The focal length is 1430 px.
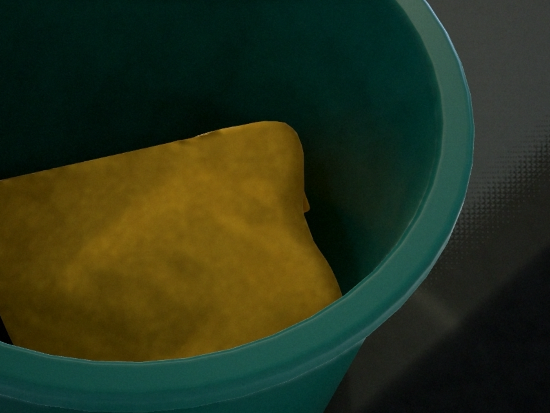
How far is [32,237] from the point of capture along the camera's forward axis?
405mm

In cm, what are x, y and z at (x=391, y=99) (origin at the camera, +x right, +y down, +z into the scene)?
(3.1, -2.9, 38.1)

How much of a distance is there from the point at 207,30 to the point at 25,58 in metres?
0.05

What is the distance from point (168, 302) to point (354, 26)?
90 mm

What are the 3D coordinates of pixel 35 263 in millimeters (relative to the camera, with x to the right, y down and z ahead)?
(-67, 16, 399)

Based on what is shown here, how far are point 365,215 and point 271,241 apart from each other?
3.3cm

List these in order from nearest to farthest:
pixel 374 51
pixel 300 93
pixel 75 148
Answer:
pixel 374 51
pixel 300 93
pixel 75 148

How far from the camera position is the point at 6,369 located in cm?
29.6

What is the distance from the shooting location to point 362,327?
12.20 inches

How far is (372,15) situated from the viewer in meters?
0.38

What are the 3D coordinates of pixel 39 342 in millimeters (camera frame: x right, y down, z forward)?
(-66, 38, 397)

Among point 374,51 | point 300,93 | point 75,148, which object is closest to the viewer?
point 374,51

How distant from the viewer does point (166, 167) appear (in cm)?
39.4

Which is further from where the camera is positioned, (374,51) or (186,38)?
(186,38)

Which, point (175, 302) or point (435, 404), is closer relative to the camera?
point (175, 302)

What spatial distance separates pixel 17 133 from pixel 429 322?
0.14 metres

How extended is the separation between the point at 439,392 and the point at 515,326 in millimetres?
35

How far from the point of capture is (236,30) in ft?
1.36

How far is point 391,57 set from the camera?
0.38m

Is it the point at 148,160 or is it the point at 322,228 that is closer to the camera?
the point at 148,160

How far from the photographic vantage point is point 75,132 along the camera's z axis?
0.44 m

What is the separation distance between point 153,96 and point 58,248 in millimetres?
65

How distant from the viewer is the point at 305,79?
412 mm
